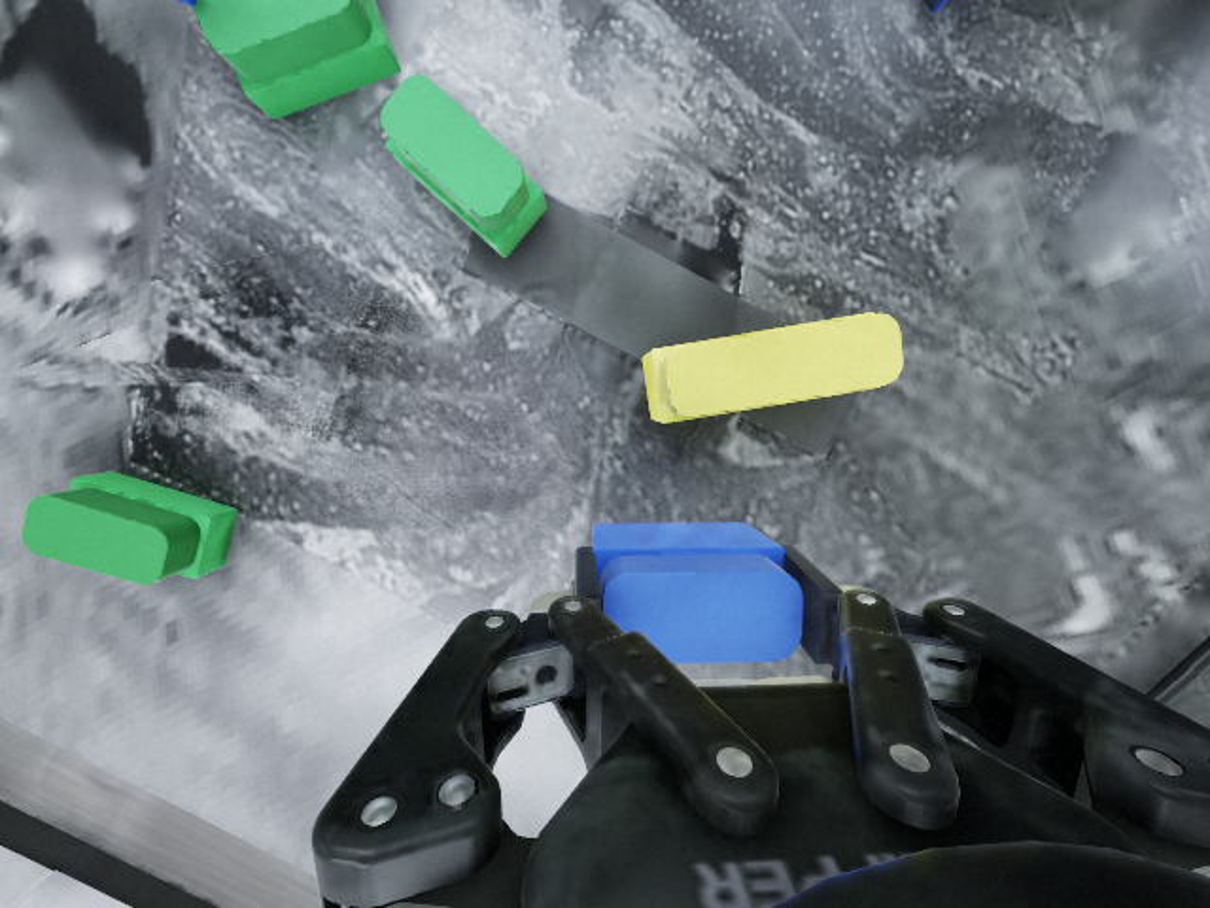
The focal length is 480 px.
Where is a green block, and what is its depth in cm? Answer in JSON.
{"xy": [106, 521], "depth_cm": 20.3}
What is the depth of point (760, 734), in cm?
8.1
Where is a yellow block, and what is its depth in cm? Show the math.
Location: (685, 381)
Endpoints: (646, 388), (901, 345)
Apparent size = sqrt((901 - 646)^2 + (388 - 345)^2) = 259 px
True size ≈ 9.8 cm
Distance = focal length * true size / apparent size = 480 * 9.8 / 259 = 18.2 cm
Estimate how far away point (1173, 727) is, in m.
0.08
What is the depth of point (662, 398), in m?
0.20
